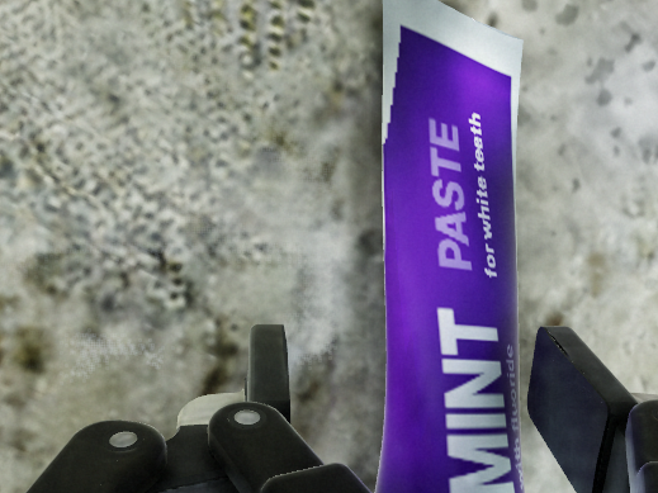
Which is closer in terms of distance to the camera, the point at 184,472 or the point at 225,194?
the point at 184,472

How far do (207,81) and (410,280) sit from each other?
0.07 metres

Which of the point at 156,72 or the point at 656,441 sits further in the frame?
the point at 156,72

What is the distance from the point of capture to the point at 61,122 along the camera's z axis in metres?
0.18

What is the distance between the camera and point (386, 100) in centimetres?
17.1

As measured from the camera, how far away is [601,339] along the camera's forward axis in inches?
8.11

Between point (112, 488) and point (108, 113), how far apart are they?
0.332 ft

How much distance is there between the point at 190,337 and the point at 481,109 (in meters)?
0.09

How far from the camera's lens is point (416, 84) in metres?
0.18

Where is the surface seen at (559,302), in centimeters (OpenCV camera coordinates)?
(6.0, 1.5, 20.3)

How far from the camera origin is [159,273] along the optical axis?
17.9cm

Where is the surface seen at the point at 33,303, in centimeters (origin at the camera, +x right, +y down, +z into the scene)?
(-6.6, 1.3, 17.2)

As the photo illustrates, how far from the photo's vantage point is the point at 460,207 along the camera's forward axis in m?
0.18

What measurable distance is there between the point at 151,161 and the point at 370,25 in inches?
2.48

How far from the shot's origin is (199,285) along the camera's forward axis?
18.1 cm

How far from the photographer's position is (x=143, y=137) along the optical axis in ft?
0.59

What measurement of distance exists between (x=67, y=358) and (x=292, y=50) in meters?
0.09

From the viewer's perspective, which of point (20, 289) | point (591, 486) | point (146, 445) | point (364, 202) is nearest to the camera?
point (146, 445)

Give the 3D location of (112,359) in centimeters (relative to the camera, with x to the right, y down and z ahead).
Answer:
(-5.0, 2.6, 17.5)

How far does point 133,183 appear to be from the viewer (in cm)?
17.9

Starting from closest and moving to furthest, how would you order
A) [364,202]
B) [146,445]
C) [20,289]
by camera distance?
[146,445] < [20,289] < [364,202]

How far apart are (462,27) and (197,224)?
7.9 cm

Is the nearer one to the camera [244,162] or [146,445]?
[146,445]
